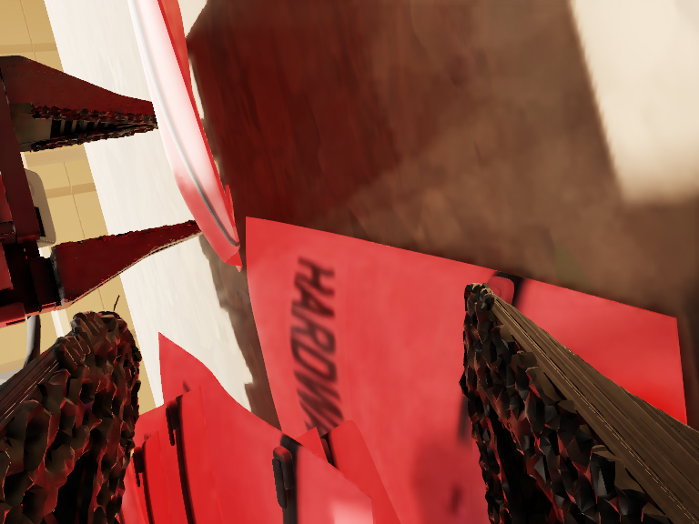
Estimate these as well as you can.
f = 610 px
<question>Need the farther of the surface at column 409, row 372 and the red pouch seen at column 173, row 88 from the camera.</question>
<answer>The surface at column 409, row 372.</answer>
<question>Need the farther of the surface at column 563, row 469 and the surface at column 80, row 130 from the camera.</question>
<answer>The surface at column 80, row 130.</answer>
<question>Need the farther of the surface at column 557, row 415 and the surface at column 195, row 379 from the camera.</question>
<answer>The surface at column 195, row 379.</answer>
